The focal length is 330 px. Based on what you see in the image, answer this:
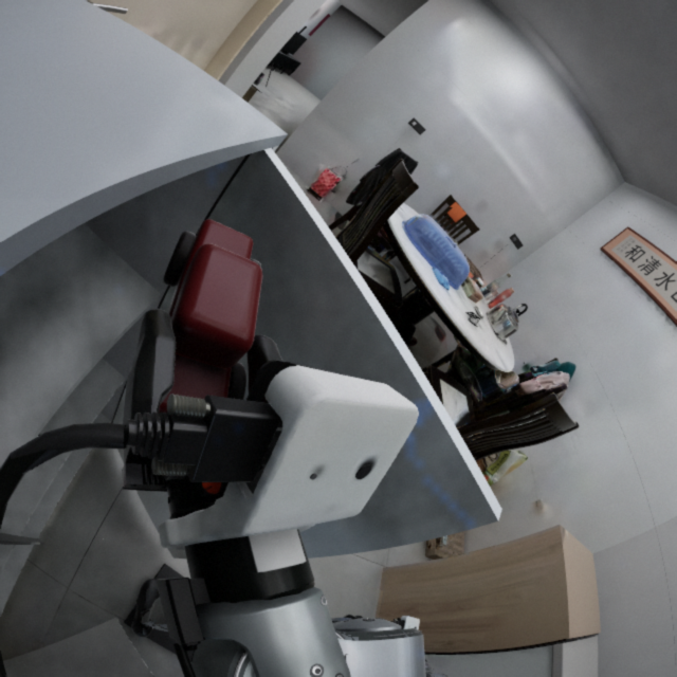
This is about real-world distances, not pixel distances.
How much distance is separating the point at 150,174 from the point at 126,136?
3.6cm

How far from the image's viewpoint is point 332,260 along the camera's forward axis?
0.930ft

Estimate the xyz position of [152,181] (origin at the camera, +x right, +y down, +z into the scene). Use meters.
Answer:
(-0.108, -0.092, 0.158)

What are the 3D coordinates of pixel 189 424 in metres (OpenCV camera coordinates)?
(-0.032, 0.019, 0.065)

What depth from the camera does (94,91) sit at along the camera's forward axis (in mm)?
141

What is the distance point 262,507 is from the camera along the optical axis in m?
0.075

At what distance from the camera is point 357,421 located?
8.2 cm

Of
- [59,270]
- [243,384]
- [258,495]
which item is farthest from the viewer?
[59,270]

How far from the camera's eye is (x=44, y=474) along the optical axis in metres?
0.430

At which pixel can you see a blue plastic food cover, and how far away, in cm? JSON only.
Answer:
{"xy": [445, 259], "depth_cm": 172.2}

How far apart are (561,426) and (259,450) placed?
5.353 feet

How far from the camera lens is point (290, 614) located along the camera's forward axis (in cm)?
8.3

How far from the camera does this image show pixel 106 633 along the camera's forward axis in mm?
423

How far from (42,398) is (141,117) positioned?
1.103 ft

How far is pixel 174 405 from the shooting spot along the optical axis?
0.202 feet

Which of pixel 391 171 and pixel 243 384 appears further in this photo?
pixel 391 171

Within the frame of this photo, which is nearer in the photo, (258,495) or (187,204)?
(258,495)

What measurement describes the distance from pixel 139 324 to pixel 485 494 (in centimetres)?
60.8
